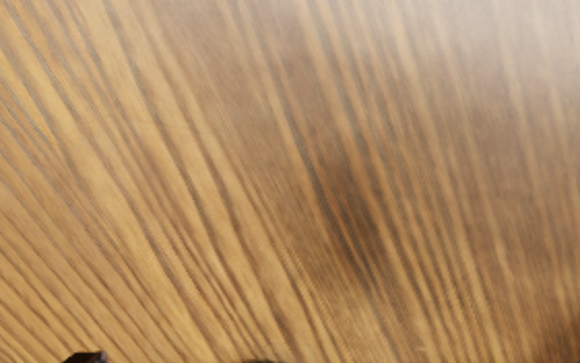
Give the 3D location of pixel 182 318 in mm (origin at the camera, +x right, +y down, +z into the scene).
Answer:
(-38, 49, 207)

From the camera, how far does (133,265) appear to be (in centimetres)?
20.1

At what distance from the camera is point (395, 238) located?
170 millimetres

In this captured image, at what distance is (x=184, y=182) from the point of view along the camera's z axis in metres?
0.18

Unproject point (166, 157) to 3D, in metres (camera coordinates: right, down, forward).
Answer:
(-0.036, -0.006, 0.178)

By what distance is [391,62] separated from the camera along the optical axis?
0.486 ft

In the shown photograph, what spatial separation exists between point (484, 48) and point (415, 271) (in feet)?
0.22

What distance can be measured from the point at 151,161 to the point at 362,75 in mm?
69

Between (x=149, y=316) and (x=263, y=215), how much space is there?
0.216 ft

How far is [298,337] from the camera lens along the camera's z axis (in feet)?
0.65

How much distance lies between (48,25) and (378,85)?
0.09 m

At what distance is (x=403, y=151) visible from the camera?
6.21 inches

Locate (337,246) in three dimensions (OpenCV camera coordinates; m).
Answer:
(0.015, 0.020, 0.177)

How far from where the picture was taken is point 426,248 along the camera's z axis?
169mm

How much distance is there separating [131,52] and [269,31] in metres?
0.04

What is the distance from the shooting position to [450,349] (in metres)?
0.18

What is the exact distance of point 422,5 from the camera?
0.14 metres
